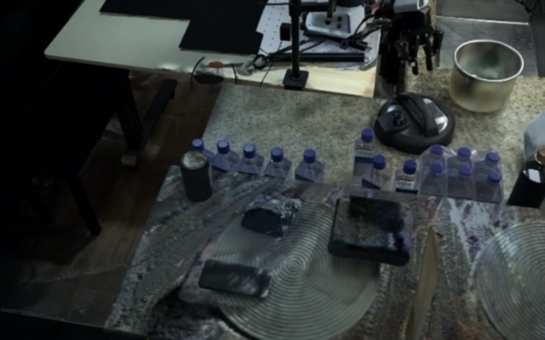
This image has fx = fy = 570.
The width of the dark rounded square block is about seventeen centimetres.
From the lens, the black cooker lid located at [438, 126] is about one hundred sixty-two centimetres away.
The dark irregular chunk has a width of eleven centimetres.
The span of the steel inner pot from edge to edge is eighteen centimetres.
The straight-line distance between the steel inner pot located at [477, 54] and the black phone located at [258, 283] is one hundred six centimetres.
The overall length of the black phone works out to fifteen centimetres.
